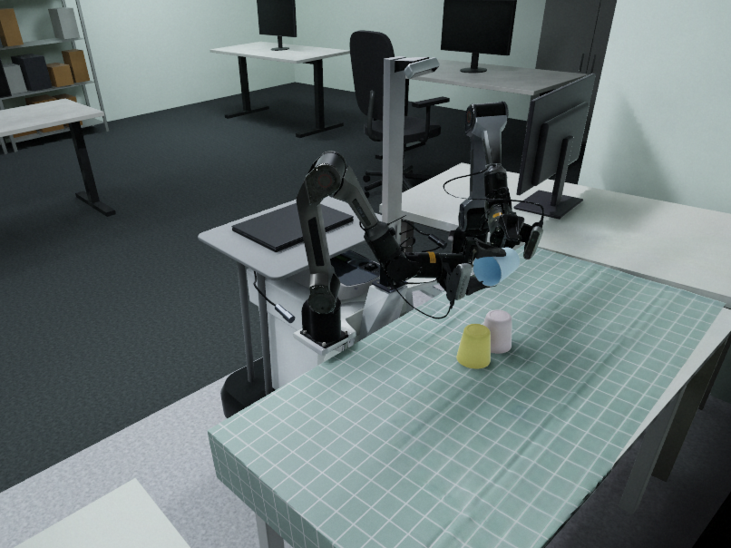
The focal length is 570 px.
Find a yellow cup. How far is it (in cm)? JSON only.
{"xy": [478, 349], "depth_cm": 126.9}
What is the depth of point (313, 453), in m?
1.101
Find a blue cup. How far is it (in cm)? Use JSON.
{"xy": [484, 270], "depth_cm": 129.3}
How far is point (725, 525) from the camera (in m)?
1.745
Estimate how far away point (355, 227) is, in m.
1.796
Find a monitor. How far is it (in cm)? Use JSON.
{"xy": [553, 122], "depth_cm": 180.9}
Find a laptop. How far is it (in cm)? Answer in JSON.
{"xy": [287, 226], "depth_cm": 178.3}
